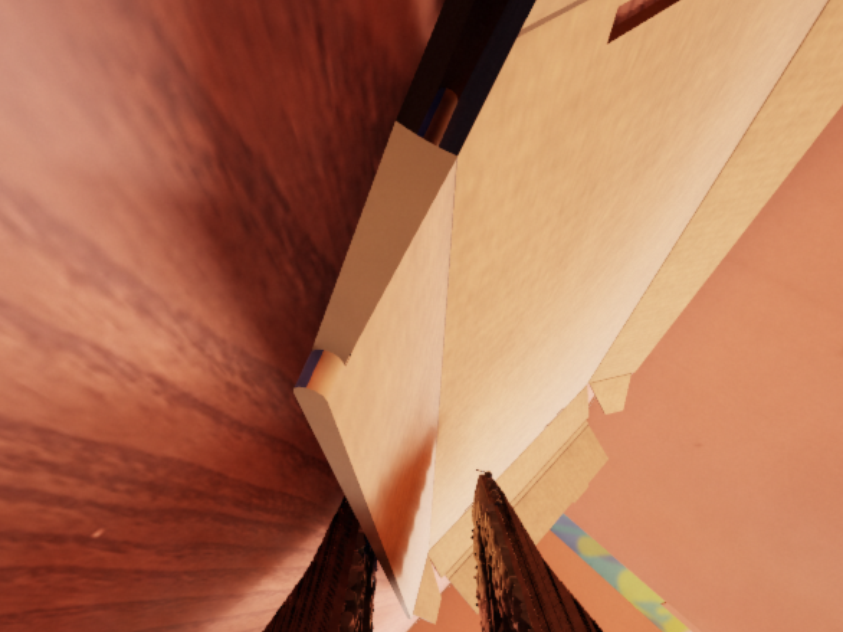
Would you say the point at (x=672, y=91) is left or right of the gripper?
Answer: Right.
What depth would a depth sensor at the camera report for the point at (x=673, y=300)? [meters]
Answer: 0.28m.
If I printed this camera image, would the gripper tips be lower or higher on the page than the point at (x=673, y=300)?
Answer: Lower.
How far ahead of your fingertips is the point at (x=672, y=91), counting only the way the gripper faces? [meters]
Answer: 0.05m.
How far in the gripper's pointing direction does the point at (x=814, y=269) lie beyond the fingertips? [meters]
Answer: 0.17m.
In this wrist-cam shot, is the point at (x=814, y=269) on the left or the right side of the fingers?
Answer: Right.
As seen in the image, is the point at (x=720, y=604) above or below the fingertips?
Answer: Below.
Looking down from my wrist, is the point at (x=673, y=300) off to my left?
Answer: Nope.
